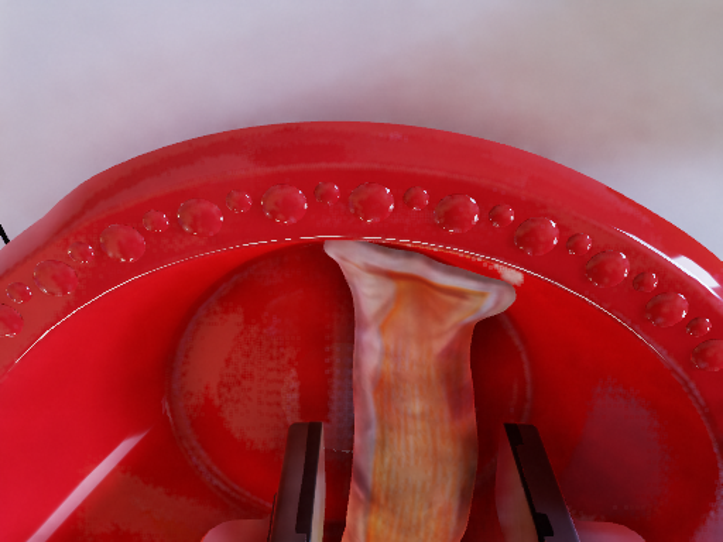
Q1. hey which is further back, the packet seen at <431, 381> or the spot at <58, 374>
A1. packet seen at <431, 381>

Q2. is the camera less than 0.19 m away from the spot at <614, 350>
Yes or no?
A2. yes

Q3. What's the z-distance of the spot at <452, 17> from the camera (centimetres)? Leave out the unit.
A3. 12.7

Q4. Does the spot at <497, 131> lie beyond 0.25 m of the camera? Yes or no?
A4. no

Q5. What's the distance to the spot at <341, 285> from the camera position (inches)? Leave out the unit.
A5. 5.9

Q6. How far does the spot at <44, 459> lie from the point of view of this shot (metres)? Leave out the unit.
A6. 0.131

